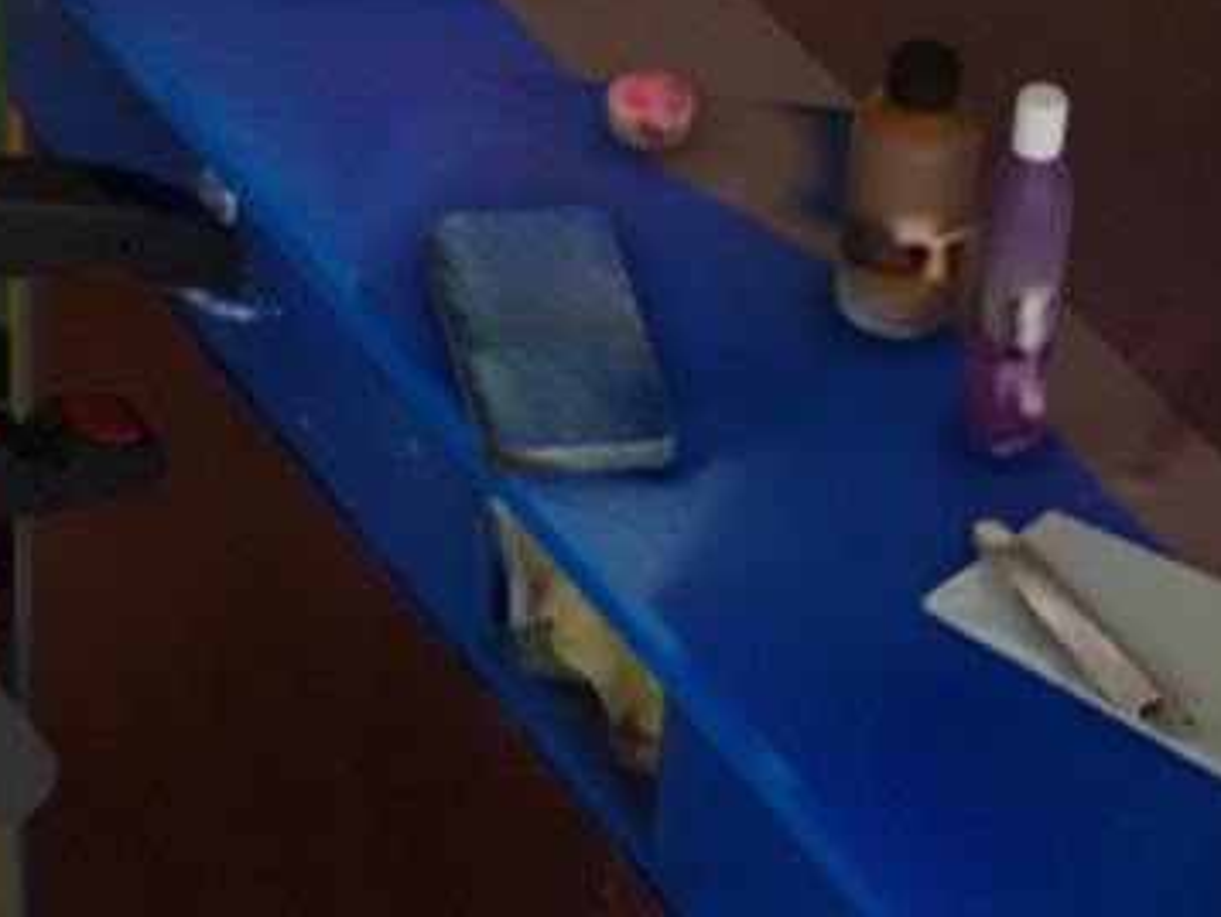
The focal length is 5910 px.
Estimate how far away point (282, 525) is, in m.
2.58
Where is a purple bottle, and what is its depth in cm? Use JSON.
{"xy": [1024, 213], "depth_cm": 220.3}
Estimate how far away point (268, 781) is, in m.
2.67
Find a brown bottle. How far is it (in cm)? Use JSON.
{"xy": [877, 289], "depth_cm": 231.8}
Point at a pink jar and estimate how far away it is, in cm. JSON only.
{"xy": [651, 118], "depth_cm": 242.4}
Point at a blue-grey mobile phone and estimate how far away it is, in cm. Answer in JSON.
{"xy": [521, 364], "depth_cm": 229.0}
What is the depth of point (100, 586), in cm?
280.7
